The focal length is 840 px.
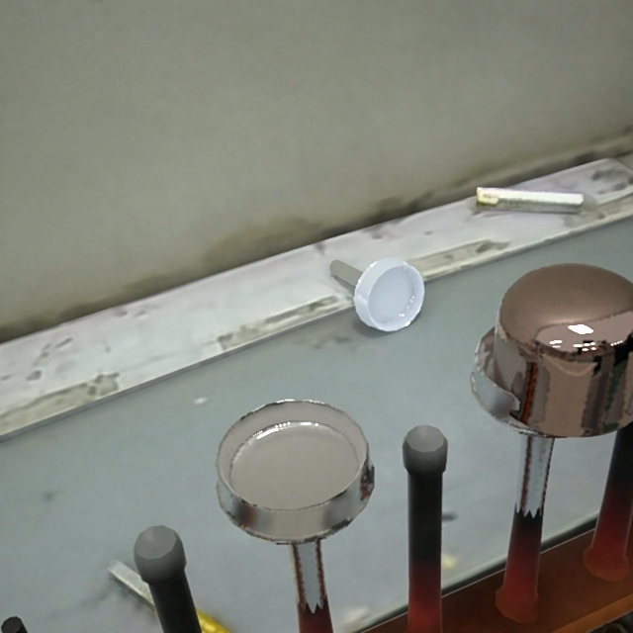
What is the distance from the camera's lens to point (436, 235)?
71.8cm

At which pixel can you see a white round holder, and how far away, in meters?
(384, 284), 0.617 meters

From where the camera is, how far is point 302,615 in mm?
332

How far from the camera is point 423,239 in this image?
71.4 centimetres

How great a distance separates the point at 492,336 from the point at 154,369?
33.6 centimetres

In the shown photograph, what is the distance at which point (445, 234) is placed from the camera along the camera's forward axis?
0.718 m

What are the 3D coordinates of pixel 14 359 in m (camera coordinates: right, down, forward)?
(-0.224, 0.032, 0.627)

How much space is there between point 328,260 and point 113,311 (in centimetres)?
17.9

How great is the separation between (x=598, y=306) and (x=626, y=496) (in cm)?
13.7

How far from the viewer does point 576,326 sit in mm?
274

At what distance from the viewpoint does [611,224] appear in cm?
71.6

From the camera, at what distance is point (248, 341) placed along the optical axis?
2.041 ft

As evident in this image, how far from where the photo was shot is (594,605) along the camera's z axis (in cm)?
40.0

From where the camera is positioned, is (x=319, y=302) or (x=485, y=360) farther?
(x=319, y=302)

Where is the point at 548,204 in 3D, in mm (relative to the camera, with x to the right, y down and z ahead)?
(199, -97, 725)

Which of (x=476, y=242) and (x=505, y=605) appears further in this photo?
(x=476, y=242)

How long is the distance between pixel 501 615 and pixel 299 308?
0.310 meters

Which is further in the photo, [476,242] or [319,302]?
[476,242]

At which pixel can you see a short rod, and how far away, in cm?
[490, 200], 73.6 cm
